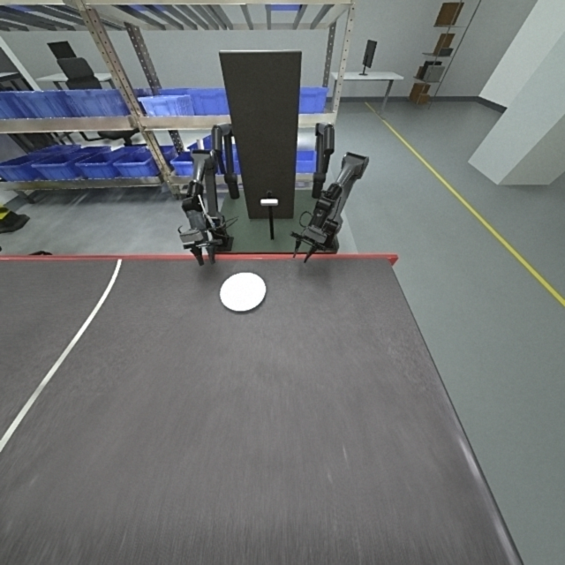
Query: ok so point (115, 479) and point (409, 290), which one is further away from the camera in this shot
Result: point (409, 290)
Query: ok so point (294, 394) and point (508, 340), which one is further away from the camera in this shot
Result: point (508, 340)
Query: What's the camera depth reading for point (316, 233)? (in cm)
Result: 66.3
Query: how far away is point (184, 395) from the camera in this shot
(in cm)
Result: 59.2
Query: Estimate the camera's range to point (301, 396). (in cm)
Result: 58.8
